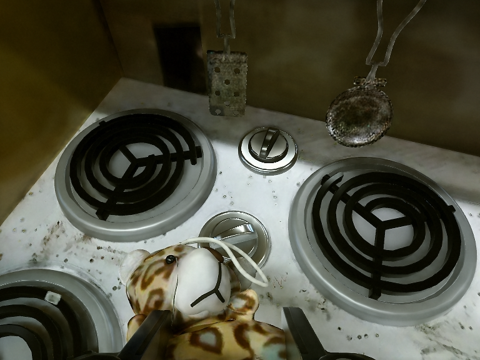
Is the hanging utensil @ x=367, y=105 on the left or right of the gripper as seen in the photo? Right
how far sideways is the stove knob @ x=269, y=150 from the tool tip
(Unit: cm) 2.9 cm to the right
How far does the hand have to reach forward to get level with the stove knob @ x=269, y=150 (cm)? Around 17.4 cm
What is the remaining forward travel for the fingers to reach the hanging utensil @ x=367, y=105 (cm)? Around 11.6 cm
